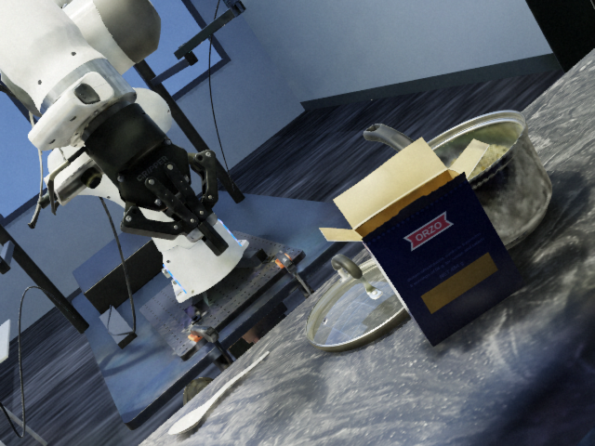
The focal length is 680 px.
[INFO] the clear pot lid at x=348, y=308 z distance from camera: 759 millimeters
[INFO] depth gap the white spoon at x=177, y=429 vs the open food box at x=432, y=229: 189 millimeters
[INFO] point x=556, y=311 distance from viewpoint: 587 millimeters
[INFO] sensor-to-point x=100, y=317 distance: 1783 millimeters
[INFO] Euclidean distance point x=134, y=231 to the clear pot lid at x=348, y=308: 247 millimeters
